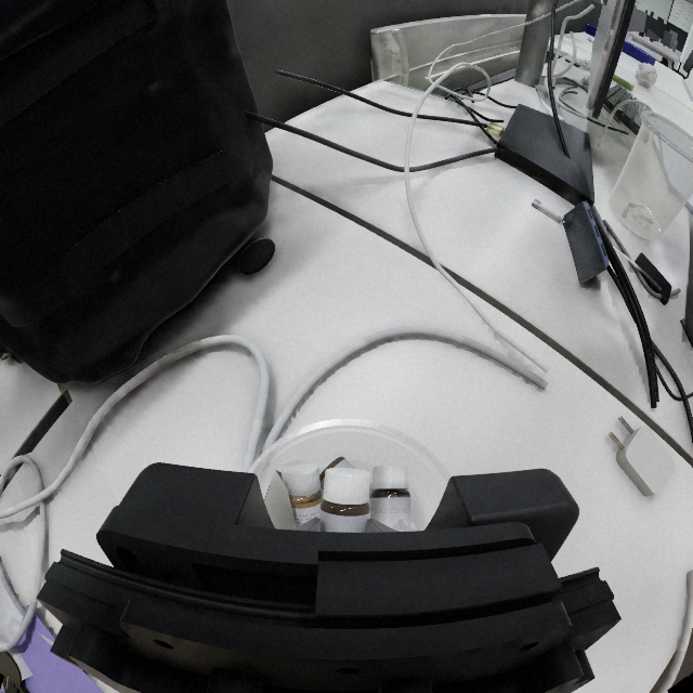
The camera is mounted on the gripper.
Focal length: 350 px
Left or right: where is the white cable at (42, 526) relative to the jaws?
left
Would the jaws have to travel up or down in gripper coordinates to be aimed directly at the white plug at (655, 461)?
down
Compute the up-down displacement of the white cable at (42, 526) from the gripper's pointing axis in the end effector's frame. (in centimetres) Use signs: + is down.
+9.8
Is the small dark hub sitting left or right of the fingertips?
right
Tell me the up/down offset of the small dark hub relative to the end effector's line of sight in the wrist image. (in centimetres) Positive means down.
-12.6
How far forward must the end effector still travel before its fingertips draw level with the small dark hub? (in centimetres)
20.1
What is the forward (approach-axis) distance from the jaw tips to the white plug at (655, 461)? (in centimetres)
4.1
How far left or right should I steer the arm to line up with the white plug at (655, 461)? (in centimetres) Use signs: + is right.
+25.2
